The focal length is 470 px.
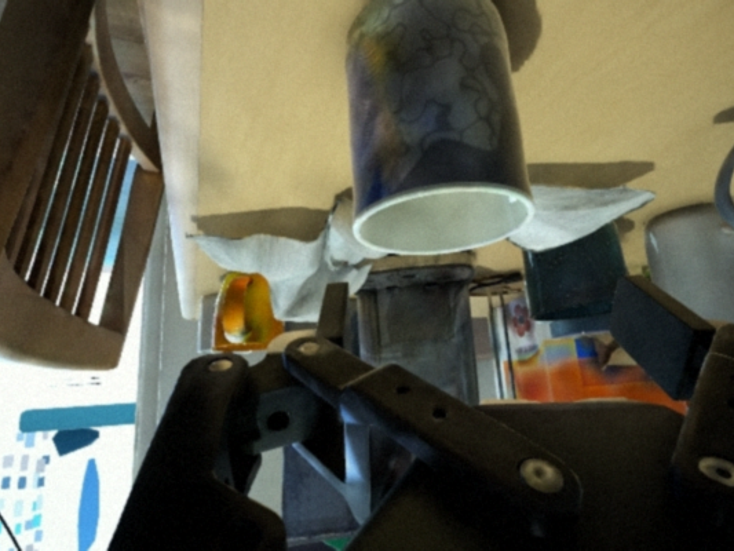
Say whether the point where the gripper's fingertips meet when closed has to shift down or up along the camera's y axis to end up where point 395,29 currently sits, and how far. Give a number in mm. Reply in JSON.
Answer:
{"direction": "up", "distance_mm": 104}

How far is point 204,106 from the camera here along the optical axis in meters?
0.264

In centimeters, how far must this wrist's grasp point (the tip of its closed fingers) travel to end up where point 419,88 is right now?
7.9

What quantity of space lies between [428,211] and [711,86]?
0.626ft

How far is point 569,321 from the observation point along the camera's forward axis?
0.547 meters

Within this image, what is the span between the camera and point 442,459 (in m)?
0.070

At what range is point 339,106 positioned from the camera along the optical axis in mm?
271

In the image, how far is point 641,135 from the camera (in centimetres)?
32.2

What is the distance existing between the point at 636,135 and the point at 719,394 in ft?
0.983

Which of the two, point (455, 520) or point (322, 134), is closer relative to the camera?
point (455, 520)

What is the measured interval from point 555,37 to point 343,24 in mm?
104

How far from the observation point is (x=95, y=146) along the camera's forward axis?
57.0 centimetres

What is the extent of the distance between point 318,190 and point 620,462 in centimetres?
33.0

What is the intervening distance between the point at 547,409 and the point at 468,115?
0.399ft

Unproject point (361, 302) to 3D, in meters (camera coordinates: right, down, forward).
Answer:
(-0.007, 0.038, 0.655)

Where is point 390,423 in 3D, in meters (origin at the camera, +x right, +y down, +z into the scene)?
(0.004, 0.025, 0.078)

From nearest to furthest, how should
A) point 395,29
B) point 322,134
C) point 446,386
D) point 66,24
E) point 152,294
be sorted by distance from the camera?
point 395,29 < point 322,134 < point 66,24 < point 446,386 < point 152,294

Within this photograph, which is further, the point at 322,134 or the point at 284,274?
the point at 284,274

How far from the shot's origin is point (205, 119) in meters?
0.276

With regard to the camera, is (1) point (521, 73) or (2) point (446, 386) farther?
(2) point (446, 386)

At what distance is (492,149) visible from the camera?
0.173 m

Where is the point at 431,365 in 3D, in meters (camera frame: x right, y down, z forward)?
(0.085, 0.118, 0.612)

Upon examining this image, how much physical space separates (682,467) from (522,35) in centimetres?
21.5

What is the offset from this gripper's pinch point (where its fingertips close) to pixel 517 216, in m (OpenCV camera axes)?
(0.030, -0.032, 0.045)

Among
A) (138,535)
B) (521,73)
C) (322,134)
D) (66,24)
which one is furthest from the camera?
(66,24)

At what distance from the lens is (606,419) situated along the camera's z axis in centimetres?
8.4

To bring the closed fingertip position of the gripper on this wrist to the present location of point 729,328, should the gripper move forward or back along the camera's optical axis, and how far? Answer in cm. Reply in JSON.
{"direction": "back", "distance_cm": 5.8}
